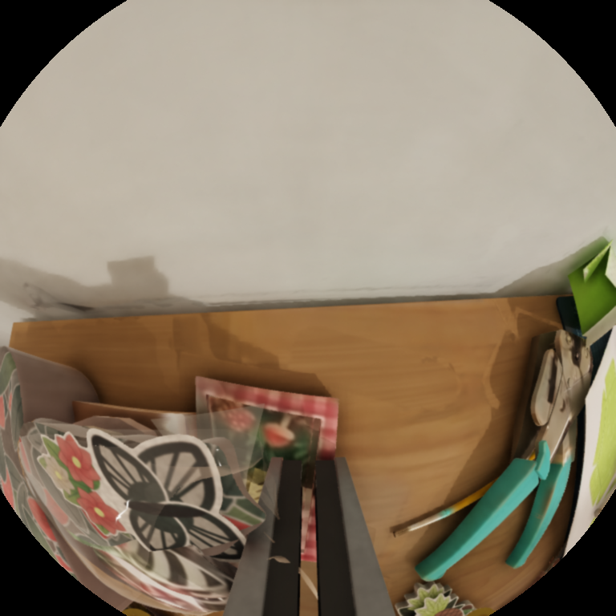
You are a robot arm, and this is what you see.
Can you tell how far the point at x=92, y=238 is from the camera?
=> 0.070 meters.
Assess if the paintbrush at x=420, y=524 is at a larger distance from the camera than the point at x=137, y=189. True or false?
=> True.
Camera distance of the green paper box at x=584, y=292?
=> 0.095 meters.
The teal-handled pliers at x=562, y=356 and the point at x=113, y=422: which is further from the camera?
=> The teal-handled pliers at x=562, y=356.
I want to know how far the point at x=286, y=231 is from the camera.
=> 0.085 meters.
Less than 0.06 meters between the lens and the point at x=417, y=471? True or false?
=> False.
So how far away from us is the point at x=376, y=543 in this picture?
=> 0.086 meters.
